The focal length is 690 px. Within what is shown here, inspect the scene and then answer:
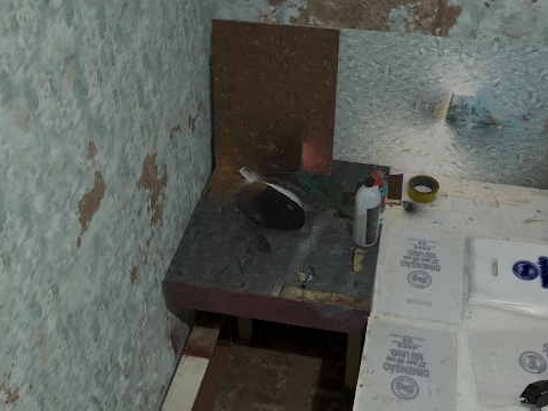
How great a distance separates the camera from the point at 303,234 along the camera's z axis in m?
2.531

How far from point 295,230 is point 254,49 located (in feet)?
2.236

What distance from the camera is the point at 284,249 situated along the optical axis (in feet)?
8.134

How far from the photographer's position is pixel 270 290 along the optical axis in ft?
7.683

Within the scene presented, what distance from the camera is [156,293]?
243.1 cm

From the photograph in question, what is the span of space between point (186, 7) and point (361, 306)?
45.84 inches

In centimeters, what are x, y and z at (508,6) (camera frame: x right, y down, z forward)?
(76.4, -64.9, 225.5)

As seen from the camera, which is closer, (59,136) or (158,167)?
(59,136)

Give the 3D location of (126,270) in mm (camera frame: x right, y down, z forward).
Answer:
(-455, 199, 2119)

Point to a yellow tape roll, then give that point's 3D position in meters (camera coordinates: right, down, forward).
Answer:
[422,195], at (0.571, -0.037, 2.650)

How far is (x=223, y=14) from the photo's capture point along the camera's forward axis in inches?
98.79

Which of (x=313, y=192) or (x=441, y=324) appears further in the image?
(x=313, y=192)

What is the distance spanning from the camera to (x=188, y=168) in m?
2.598

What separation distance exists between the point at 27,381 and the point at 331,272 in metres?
1.117

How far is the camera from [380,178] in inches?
95.37

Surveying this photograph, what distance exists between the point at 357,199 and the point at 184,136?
2.189ft

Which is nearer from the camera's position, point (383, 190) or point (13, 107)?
point (13, 107)

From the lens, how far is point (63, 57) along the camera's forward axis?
1575 mm
